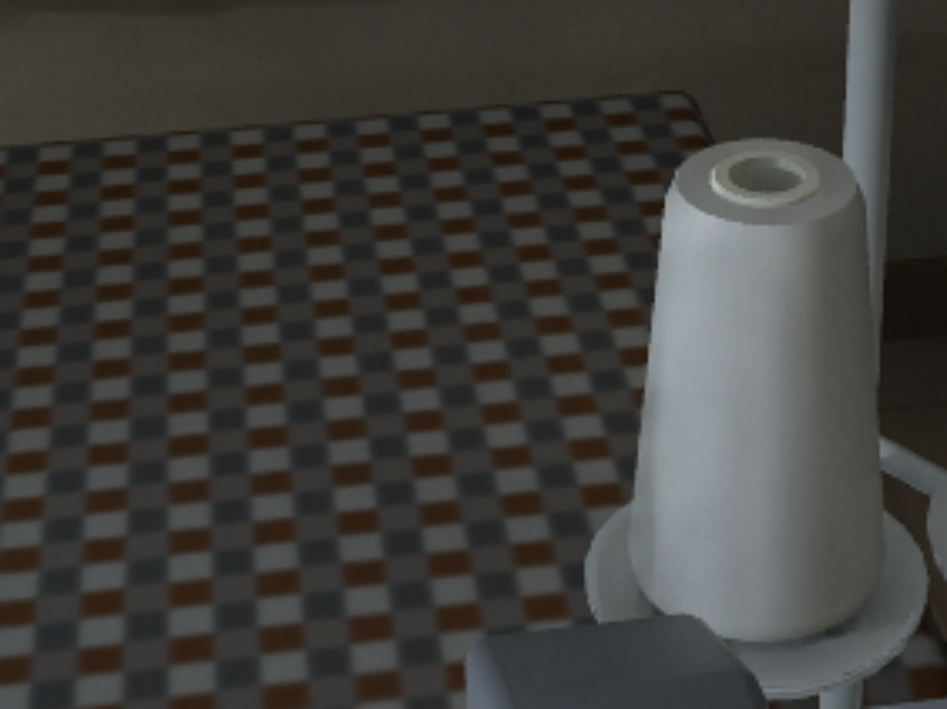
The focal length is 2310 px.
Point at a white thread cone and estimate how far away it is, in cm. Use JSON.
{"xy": [753, 458], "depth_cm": 50.4}
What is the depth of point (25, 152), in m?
1.096
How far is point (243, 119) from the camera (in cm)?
212.1
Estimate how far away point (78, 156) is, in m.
1.093
